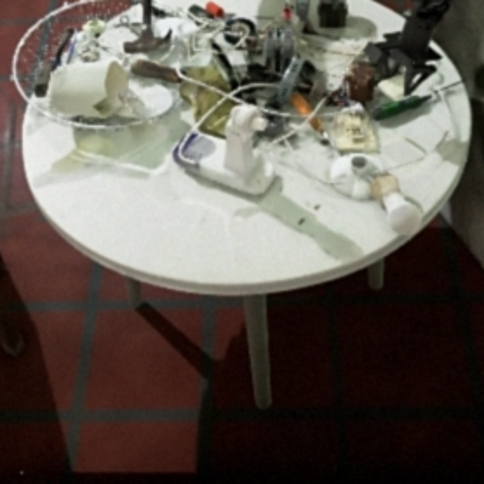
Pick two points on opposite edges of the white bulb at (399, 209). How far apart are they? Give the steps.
Actual size ≈ 12.9 cm
Opposite edges: (379, 175), (413, 233)
Size in the image = √((413 − 379)² + (233 − 175)²) = 67 px
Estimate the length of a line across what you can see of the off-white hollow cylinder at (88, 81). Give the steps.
Actual size ≈ 11.2 cm
Opposite edges: (88, 62), (88, 116)
Size in the image = 116 − 62 = 54 px
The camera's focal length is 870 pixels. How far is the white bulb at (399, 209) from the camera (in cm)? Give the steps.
Depth = focal length × actual size / size in the image = 870 × 12.9 / 67 = 167.5 cm
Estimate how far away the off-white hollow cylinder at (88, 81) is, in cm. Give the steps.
Depth = focal length × actual size / size in the image = 870 × 11.2 / 54 = 180.4 cm
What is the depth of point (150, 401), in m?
2.207
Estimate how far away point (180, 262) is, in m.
1.623
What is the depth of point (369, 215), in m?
1.650
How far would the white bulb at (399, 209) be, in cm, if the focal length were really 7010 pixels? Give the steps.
Depth = focal length × actual size / size in the image = 7010 × 12.9 / 67 = 1349.7 cm
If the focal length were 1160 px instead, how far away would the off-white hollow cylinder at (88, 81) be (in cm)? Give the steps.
Depth = focal length × actual size / size in the image = 1160 × 11.2 / 54 = 240.6 cm
